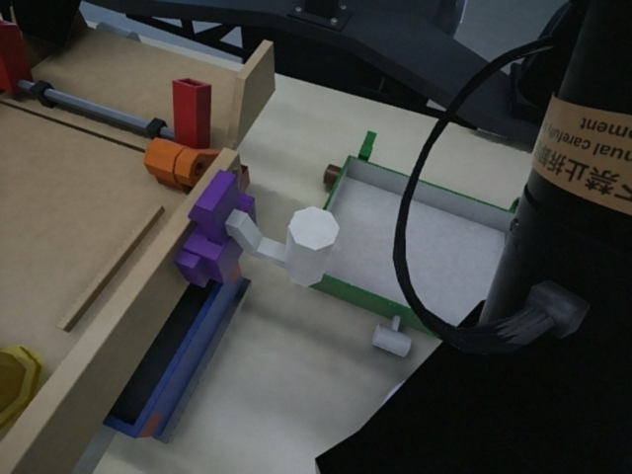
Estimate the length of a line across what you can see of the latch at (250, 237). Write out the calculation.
Physical span: about 4.8 cm
Opposite edges: (188, 212), (325, 267)
Span in pixels = sqrt((325 - 188)^2 + (267 - 212)^2) = 148 px
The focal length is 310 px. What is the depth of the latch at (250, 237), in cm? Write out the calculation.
Depth = focal length * physical span / span in pixels = 310 * 4.8 / 148 = 10.1 cm
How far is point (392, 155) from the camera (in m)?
0.341
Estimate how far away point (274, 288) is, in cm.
24.8
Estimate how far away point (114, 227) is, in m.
0.131
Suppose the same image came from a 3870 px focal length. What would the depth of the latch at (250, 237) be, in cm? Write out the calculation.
Depth = focal length * physical span / span in pixels = 3870 * 4.8 / 148 = 125.5 cm
